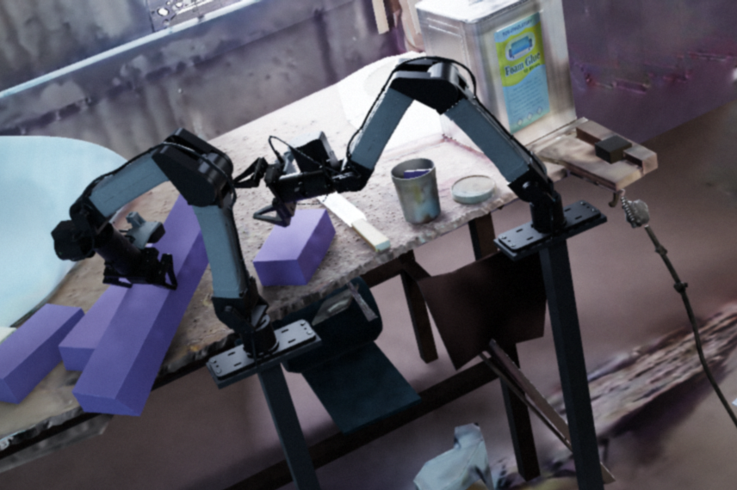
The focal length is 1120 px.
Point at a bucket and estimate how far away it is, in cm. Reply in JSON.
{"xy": [424, 194], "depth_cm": 232.4}
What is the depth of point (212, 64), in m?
3.429
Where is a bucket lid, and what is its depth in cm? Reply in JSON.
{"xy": [478, 186], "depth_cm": 240.6}
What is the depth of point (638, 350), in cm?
330.8
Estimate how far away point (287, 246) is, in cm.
229.2
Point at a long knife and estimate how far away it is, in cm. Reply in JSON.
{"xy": [360, 223], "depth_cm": 238.6}
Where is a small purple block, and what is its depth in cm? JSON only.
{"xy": [21, 370], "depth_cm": 217.2}
